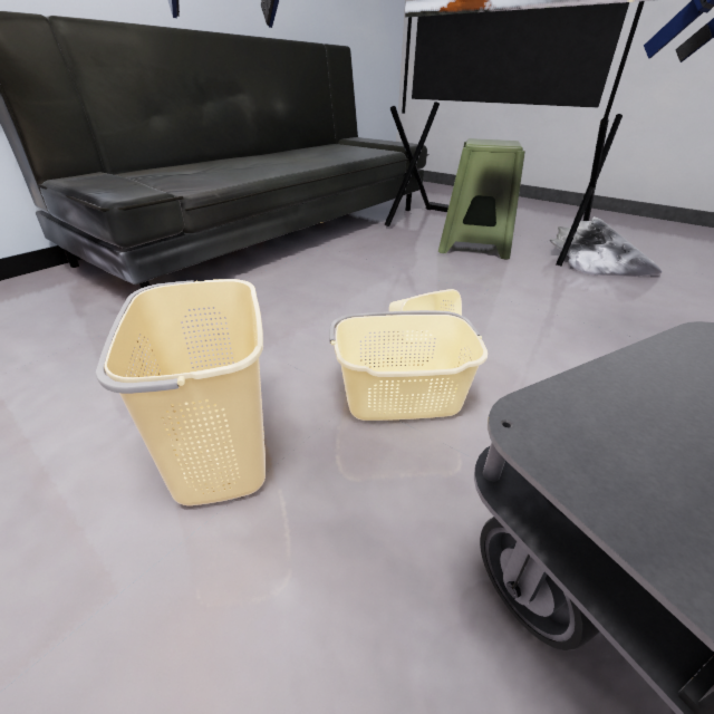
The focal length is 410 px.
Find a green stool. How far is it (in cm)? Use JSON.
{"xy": [489, 200], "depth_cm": 177.9}
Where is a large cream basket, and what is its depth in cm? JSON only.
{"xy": [198, 427], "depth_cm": 64.1}
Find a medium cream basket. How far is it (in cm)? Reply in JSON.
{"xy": [388, 391], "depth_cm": 89.9}
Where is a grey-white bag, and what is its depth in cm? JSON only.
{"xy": [613, 254], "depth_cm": 172.5}
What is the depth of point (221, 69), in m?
1.806
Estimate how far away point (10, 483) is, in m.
0.807
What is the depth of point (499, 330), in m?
1.337
